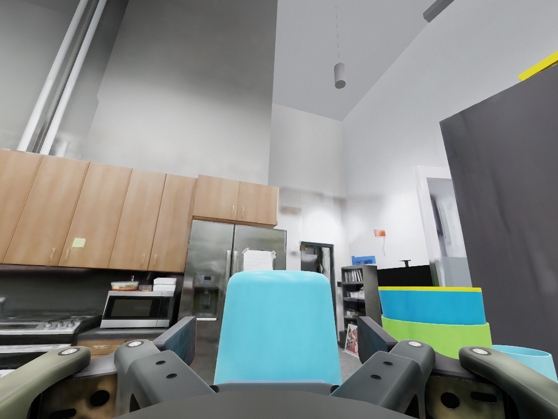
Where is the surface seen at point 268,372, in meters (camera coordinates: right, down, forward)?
(-0.004, 0.063, 0.095)

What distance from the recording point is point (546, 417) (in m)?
0.054

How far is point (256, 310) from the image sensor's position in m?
0.104

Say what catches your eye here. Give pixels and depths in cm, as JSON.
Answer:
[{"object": "blue cup", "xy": [450, 307], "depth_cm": 20.2}]

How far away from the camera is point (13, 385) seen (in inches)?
2.41

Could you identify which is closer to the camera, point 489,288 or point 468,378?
point 468,378

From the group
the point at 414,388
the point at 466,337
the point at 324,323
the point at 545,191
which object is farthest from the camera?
the point at 545,191

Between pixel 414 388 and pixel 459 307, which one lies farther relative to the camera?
pixel 459 307

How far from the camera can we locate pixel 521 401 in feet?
0.200

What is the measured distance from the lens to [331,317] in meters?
0.115

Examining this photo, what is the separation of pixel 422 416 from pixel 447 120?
114.2 centimetres

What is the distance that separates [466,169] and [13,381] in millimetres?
1088

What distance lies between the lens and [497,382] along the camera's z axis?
0.226 ft

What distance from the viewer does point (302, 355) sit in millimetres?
98

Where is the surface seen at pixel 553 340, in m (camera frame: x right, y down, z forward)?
(0.693, 0.330, 0.613)

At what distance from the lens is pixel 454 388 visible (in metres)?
0.077

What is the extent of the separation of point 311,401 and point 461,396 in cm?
9.1

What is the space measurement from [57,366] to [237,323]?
0.193 ft
